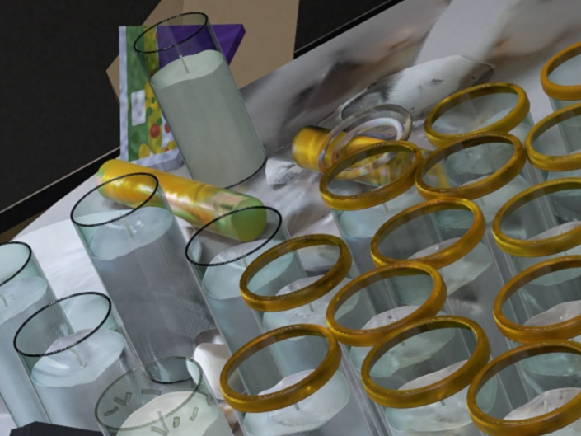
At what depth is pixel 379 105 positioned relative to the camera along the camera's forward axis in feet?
4.998

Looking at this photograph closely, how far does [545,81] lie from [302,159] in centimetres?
35.1

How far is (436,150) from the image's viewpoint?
123.3 centimetres

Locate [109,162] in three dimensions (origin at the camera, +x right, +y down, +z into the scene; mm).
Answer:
(-164, -50, 1684)

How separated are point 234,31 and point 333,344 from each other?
76.9 cm

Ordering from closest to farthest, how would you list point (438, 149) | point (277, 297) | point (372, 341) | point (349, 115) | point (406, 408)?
point (406, 408)
point (372, 341)
point (277, 297)
point (438, 149)
point (349, 115)

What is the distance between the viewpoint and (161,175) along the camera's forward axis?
63.75 inches

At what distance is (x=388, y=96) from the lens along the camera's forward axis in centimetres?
162.0

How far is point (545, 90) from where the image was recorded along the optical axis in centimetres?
126.2

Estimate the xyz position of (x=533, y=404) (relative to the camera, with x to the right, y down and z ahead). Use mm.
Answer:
(132, 101, 1015)

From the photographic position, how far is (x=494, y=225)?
112.4 cm

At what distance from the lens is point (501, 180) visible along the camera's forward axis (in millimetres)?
1176

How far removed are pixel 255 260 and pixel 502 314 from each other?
214mm

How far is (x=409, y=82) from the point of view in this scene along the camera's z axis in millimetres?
1645

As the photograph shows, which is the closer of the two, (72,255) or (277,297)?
(277,297)

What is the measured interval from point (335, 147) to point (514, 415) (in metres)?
0.541

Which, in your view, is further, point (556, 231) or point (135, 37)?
point (135, 37)

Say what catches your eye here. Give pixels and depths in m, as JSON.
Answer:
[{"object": "translucent ring", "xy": [409, 123], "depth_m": 1.483}]
